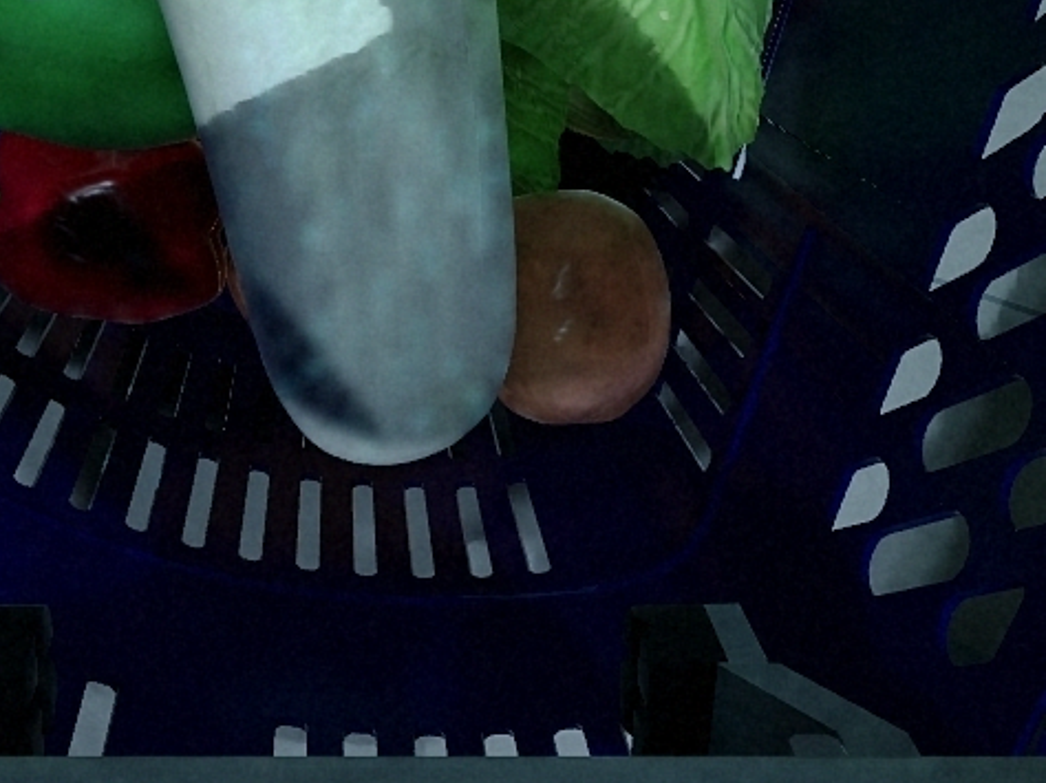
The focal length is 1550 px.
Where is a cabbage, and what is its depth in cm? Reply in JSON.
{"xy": [367, 47], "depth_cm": 31.6}
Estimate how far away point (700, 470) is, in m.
0.398
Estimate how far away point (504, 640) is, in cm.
37.4
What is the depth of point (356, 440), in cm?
36.8
